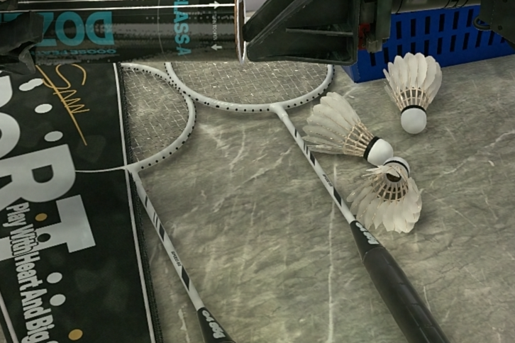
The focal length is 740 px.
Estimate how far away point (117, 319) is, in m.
0.579
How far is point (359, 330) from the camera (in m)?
0.573
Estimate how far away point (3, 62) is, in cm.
55.6
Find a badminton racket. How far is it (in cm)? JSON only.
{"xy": [396, 285], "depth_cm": 57.4}
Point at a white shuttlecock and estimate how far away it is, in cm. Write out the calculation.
Position in the image: (421, 73)
Opposite edges: (392, 101), (441, 78)
Size in pixels = √((441 - 392)² + (101 - 78)²) = 54 px
True size ≈ 6.1 cm
Depth = focal length · true size / size in pixels = 740 · 6.1 / 54 = 83.6 cm
